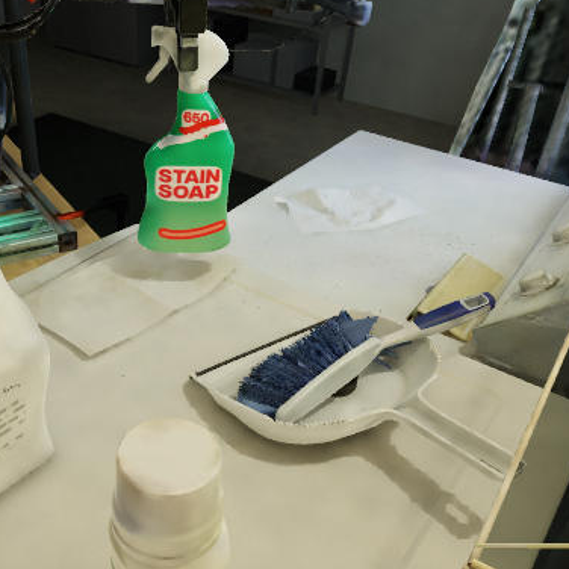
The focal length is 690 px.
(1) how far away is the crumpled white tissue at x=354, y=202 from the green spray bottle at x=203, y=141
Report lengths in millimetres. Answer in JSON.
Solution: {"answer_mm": 628}
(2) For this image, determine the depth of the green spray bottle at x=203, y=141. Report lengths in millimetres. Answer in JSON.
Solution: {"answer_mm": 803}
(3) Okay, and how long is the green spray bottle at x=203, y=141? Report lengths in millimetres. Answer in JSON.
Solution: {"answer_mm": 195}
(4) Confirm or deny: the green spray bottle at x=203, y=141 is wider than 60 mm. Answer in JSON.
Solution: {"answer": true}
